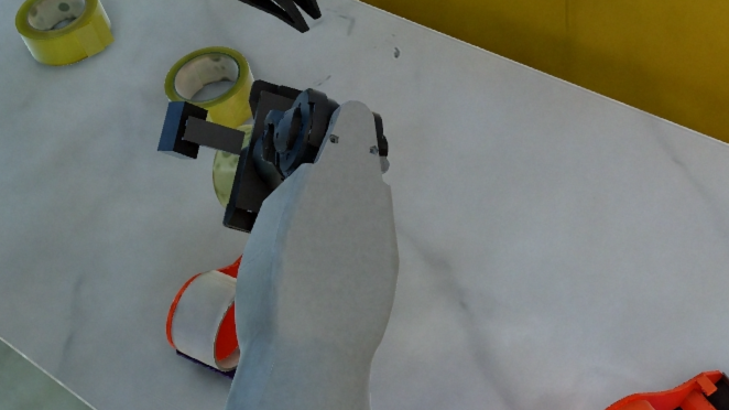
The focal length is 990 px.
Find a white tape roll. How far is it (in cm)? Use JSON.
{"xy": [195, 331], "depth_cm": 91.7}
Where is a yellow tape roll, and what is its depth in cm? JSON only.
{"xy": [88, 30], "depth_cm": 126.5}
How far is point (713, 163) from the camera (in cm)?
104.3
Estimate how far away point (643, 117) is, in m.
1.09
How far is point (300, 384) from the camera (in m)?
0.62
